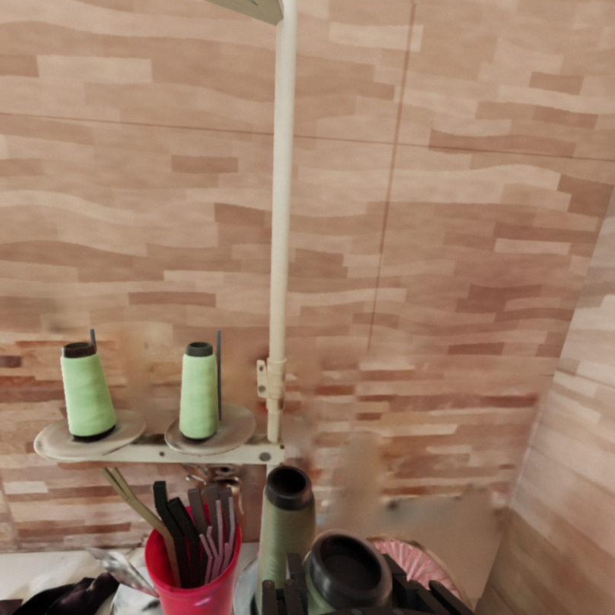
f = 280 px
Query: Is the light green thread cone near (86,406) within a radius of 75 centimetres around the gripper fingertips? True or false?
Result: True.
